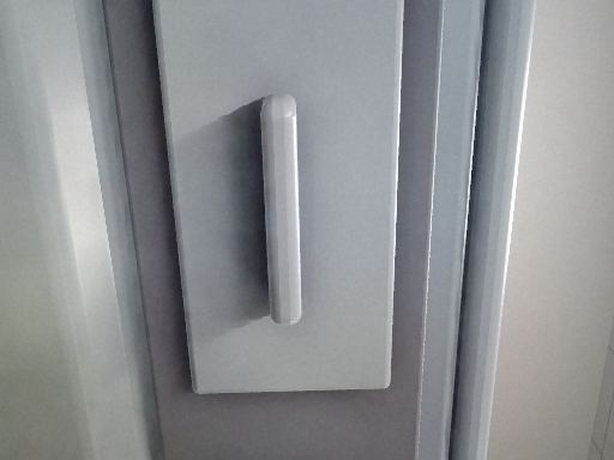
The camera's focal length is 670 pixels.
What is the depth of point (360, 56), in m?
0.13
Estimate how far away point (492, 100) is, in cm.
14.4
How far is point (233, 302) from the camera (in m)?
0.16
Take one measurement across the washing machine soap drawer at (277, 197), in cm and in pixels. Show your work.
Real size ≈ 4.9 cm
Edge pixels: (172, 197), (396, 197)
Size in pixels = 396 - 172 = 224 px
